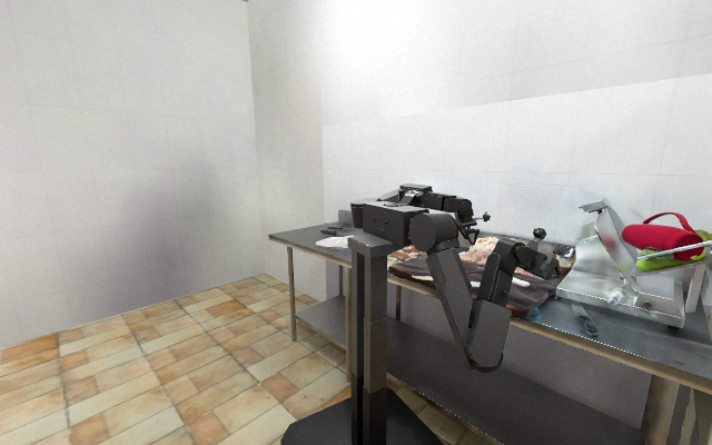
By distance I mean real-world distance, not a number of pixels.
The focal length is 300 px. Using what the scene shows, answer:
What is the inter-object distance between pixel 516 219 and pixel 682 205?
2.087 ft

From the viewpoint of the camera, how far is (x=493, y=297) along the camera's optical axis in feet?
2.779

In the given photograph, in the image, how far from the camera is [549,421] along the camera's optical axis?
1.427 m

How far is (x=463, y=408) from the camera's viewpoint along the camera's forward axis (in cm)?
150.0

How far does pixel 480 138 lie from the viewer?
5.855 feet

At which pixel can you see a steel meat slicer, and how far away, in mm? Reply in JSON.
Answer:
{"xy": [591, 284], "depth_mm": 1205}

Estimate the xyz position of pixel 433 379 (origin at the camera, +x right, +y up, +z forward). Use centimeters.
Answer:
(43.3, -88.2, 169.9)

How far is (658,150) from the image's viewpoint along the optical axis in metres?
1.269

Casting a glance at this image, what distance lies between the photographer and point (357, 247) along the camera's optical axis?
1080 millimetres

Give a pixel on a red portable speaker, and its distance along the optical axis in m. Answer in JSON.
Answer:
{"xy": [644, 236], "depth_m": 1.034}

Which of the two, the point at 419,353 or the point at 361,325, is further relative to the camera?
the point at 419,353

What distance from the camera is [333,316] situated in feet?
7.881

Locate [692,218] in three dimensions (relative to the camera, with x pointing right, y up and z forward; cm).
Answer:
(136.1, 1.6, 122.7)

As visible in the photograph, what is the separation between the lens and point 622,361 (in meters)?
0.867

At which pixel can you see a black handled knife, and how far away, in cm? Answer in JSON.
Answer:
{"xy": [594, 330], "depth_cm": 92.8}

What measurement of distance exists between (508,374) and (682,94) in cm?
153.9

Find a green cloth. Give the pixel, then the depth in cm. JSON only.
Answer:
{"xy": [664, 258], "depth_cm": 95.3}

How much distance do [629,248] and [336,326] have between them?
175.1cm

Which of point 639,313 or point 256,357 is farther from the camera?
point 256,357

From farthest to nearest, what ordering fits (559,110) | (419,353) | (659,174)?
1. (419,353)
2. (559,110)
3. (659,174)

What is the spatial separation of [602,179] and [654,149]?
0.205 metres
